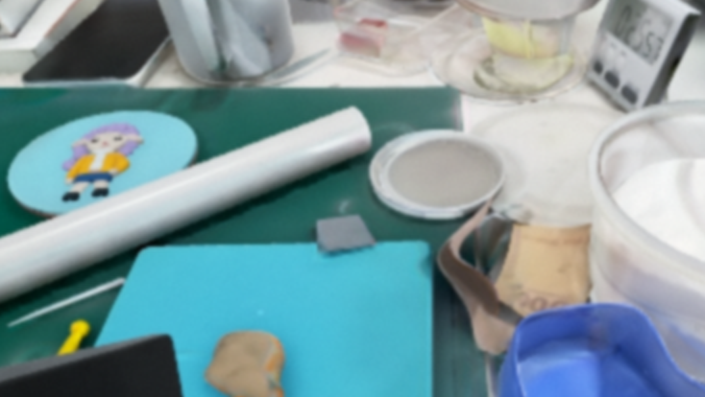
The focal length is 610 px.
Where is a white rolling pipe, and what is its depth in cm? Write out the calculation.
Location: (99, 228)
Edge pixels: (113, 196), (132, 248)
Apparent span = √((132 − 113)² + (248 − 196)²) = 55 px
Actual span ≈ 2.5 cm
Depth = focal length × actual span ÷ apparent span = 610 × 2.5 ÷ 55 = 27.7 cm
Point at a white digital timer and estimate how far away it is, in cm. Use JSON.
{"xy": [653, 40], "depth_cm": 34.7}
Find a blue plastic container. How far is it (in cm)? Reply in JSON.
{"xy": [608, 385], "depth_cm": 23.4}
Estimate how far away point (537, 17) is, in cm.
35.7
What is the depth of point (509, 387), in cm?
20.9
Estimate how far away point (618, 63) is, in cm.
37.6
